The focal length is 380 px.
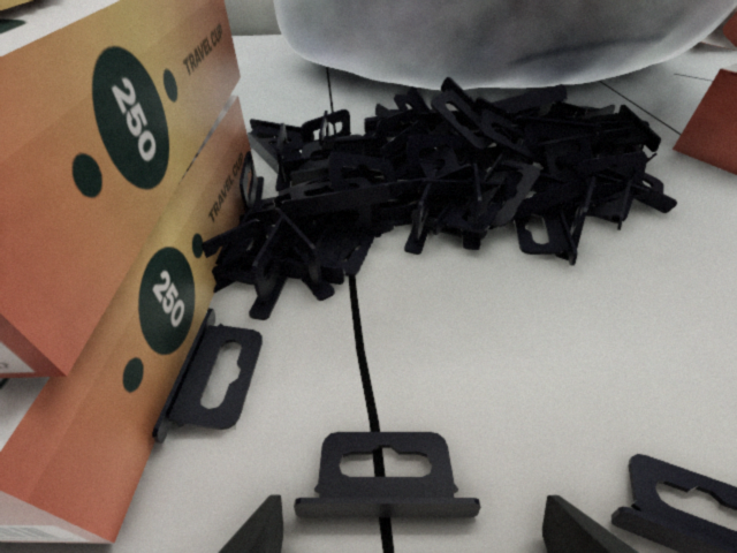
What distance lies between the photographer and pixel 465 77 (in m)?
0.312

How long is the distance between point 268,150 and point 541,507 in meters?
0.238

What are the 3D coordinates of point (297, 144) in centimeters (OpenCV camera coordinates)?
(-4.7, -8.7, 25.3)

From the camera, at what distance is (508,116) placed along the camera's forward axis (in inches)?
8.70

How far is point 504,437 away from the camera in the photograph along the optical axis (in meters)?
0.130

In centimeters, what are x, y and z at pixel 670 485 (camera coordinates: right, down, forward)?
(9.3, 6.4, 11.8)

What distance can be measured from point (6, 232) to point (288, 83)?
0.349m

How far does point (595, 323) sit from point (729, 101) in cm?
19.6

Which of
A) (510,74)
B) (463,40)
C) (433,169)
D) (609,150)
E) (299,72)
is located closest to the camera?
(433,169)

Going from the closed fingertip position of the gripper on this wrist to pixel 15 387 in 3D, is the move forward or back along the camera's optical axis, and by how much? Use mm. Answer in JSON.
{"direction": "back", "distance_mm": 23}

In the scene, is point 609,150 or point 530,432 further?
point 609,150

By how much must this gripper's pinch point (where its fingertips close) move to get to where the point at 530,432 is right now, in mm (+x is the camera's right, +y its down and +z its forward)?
(43, -12, 25)

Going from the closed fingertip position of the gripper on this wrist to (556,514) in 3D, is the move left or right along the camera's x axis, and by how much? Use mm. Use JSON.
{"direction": "right", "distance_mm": 36}

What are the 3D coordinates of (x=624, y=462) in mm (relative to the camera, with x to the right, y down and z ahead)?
(83, 60, 125)

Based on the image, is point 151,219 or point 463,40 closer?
point 151,219

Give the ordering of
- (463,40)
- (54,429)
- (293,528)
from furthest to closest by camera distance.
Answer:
(463,40) > (293,528) > (54,429)

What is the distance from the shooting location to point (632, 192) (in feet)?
0.713

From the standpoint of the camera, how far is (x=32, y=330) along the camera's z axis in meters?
0.075

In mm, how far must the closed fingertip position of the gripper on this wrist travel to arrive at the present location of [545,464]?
48

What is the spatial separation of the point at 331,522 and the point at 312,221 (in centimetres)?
14.0

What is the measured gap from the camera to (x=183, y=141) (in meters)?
0.143

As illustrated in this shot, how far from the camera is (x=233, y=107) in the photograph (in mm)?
198

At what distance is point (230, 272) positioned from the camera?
179 millimetres

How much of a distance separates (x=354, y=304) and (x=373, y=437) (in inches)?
2.39

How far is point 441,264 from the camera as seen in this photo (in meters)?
0.191

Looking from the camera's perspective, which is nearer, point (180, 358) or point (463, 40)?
point (180, 358)
